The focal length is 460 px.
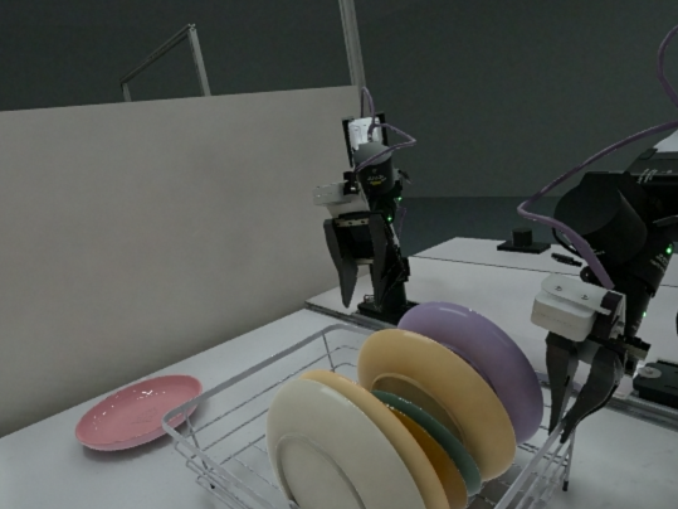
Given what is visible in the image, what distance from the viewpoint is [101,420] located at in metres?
0.81

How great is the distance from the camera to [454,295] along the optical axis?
1.09 metres

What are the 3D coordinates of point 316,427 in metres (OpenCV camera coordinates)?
(-0.018, 0.138, 0.367)

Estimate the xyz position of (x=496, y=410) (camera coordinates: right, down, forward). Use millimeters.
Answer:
(146, 144, 417)

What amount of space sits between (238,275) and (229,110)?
1.289 ft

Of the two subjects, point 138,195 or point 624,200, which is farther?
point 138,195

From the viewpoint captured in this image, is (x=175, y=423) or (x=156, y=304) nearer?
(x=175, y=423)

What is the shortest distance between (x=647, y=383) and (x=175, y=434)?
61.3 centimetres

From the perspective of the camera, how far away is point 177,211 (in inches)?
40.94

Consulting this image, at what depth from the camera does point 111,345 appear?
38.60 inches

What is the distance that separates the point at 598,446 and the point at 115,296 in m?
0.90

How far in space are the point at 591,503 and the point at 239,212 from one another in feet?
2.99

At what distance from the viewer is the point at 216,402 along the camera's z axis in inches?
31.94

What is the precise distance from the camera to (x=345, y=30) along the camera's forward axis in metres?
1.30

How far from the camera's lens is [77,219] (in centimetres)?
92.3

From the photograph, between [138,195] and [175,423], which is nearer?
[175,423]

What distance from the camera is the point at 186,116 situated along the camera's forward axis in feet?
3.40
